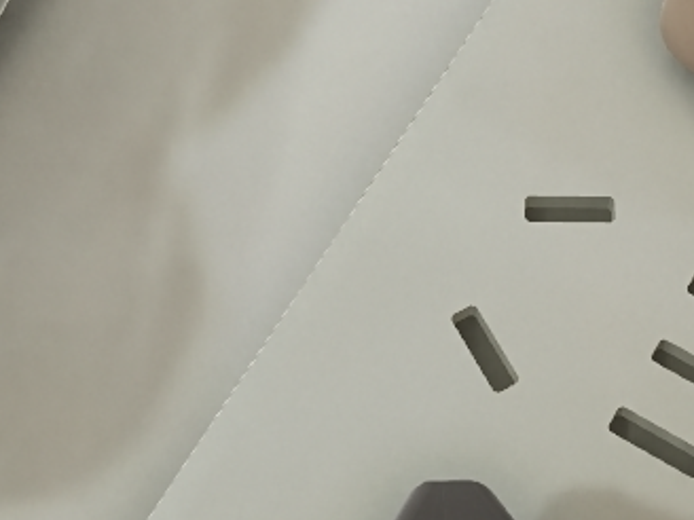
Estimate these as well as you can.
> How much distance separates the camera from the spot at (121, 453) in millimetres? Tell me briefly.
Close to 150 mm.
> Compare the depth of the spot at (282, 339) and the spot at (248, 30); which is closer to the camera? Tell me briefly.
The spot at (282, 339), I think.
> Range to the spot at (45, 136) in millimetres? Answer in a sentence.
The camera is 162 mm from the spot at (45, 136).
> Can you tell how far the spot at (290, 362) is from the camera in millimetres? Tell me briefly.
Maybe 119 mm.
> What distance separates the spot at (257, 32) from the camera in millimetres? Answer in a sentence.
The depth is 165 mm.
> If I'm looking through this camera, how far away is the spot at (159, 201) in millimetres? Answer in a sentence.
I'd estimate 159 mm.
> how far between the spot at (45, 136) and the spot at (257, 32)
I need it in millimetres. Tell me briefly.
About 24 mm apart.
